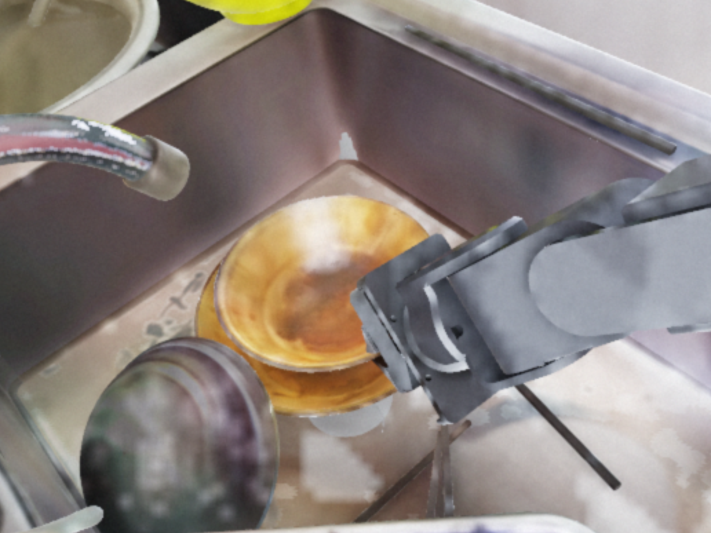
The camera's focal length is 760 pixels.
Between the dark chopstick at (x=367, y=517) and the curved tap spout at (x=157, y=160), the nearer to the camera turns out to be the curved tap spout.
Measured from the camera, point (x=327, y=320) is 0.607 meters away.
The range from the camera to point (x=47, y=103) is 0.754 meters.
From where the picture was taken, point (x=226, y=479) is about 0.488 meters away.
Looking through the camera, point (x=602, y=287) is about 0.314 meters away.
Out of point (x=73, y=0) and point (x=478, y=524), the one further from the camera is point (x=73, y=0).
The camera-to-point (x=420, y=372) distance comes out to 0.448 meters.
